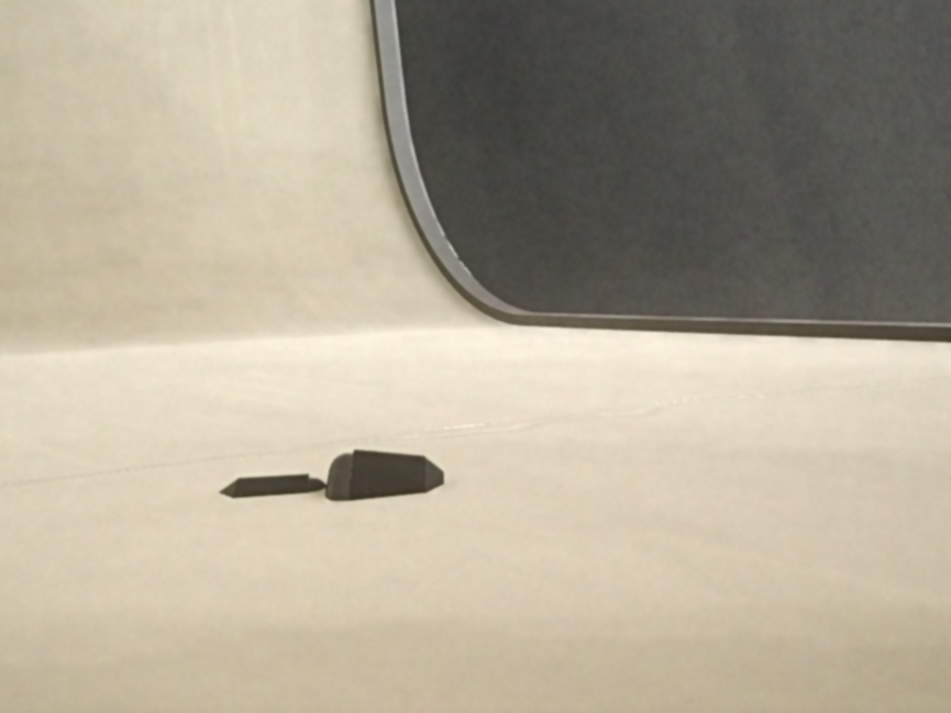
Straight-line range from the fingertips to pixel [342, 122]: 199 mm.
Pixel [37, 19] sits 270 mm from the camera.
Relative to the end effector, pixel [37, 19] falls on the left.
